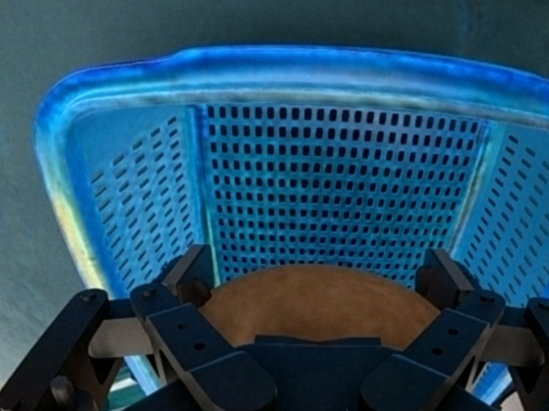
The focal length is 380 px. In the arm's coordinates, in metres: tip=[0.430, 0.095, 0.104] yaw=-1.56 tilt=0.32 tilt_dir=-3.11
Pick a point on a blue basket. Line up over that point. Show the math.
Blue basket: at (110, 121)
Going straight down, the gripper lands at: (317, 149)
Gap right in the image ≈ -0.090 m
Gap up in the image ≈ 0.054 m
Image right, in the arm's axes = (cos(yaw), sin(yaw)) = (cos(-1.56), sin(-1.56)) = (0.011, -1.000)
Image up, in the arm's axes = (-sin(yaw), cos(yaw)) = (1.000, 0.011)
Move = gap right * image right + gap up * image up = -0.090 * (0.011, -1.000) + 0.054 * (1.000, 0.011) = (0.053, 0.091) m
Target = tip + move = (0.430, 0.095) + (0.053, 0.091) = (0.483, 0.186) m
Length of the move = sqrt(0.053^2 + 0.091^2) = 0.105 m
Lined up before the move (within 0.02 m)? 0.105 >= 0.02, so no
